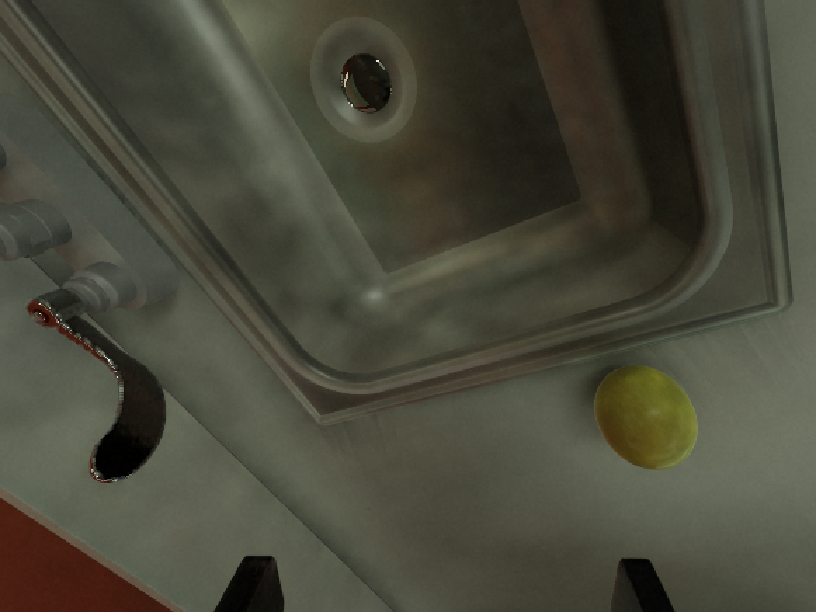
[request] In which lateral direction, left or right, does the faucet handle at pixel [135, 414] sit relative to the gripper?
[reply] left
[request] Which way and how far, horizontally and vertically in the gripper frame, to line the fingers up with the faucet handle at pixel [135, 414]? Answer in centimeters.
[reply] 19.7 centimeters to the left / 5.0 centimeters down
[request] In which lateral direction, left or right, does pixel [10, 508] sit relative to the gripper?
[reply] left
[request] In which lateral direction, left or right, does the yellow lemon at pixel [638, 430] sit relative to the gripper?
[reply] right
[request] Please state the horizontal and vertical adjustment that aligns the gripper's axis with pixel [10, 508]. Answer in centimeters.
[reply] 30.2 centimeters to the left / 12.5 centimeters down
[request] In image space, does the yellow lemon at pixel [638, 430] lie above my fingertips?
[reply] yes
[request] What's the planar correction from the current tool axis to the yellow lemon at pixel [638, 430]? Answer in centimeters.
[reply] 10.6 centimeters to the right / 4.7 centimeters down
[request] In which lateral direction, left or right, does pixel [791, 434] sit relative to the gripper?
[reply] right
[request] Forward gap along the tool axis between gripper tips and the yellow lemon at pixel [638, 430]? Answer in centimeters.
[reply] approximately 8.7 centimeters
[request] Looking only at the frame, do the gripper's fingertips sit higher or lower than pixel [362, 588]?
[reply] higher
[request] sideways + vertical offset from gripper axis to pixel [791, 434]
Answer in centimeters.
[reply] 24.4 centimeters to the right / 9.0 centimeters down
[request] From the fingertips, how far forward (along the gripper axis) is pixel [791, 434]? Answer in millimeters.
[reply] approximately 129 millimeters
